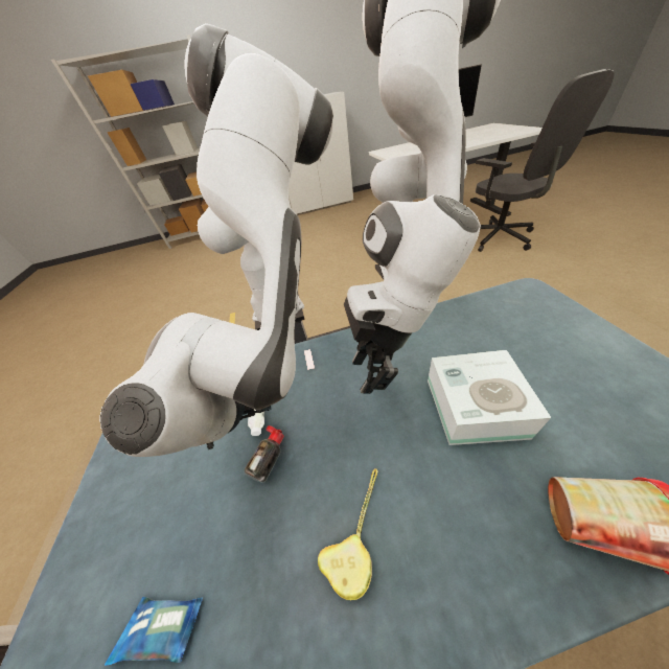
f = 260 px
In this image, the depth of the product box at (489, 387) is roughly 20.3 inches.
The depth offset of the blue packet at (159, 619) relative to the point at (187, 327) is 3.1 inches.
Of the yellow case at (351, 568) and the dark bottle at (268, 460), the one nearer the lens is the yellow case.
The camera's distance to the point at (284, 194) comes out to 12.8 inches.
A straight line from the product box at (489, 387) to the yellow case at (351, 568) would be 15.7 inches long.
